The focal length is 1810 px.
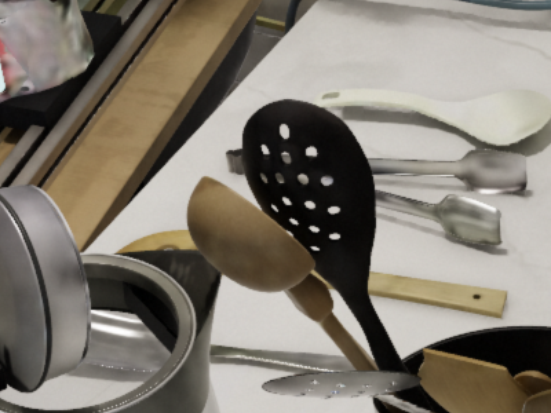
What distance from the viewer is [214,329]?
4.251 feet

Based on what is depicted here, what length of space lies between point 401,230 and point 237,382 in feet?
0.650

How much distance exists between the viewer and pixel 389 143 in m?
1.456

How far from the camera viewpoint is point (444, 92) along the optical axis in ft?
4.945

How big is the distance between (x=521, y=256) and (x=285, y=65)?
0.319 metres

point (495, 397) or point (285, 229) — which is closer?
point (495, 397)

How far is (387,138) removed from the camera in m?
1.462

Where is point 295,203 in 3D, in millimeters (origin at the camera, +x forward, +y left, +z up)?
(911, -10, 2)

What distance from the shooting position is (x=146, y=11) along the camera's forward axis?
1920 millimetres

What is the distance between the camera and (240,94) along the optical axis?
1524 mm

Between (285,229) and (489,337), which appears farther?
(489,337)

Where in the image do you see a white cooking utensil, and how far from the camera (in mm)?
(497, 119), 1470 mm

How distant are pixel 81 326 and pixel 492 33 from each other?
775mm

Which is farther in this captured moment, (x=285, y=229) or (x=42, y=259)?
(x=285, y=229)

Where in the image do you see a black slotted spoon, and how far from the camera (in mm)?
(305, 117), 902 mm

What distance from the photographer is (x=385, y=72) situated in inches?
60.49

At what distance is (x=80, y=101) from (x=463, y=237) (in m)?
0.577

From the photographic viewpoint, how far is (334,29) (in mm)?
1593

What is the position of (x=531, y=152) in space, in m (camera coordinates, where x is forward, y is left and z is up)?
(1.436, -0.203, 0.043)
